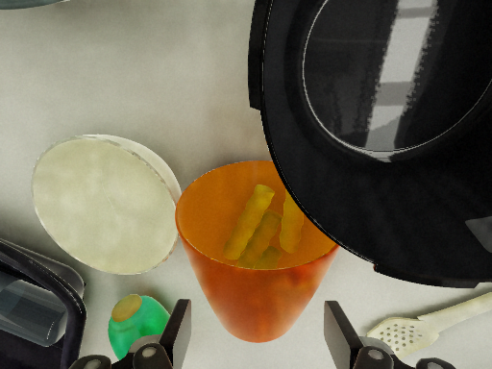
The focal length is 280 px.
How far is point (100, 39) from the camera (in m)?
0.149
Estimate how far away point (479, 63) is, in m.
0.128
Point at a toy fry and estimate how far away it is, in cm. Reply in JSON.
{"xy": [240, 239], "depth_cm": 16.5}
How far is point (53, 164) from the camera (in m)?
0.152
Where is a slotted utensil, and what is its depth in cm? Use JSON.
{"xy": [418, 329], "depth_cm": 19.1}
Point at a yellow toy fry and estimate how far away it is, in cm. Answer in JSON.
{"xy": [259, 232], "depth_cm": 16.8}
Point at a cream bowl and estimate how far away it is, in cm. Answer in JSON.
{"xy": [79, 198], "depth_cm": 17.5}
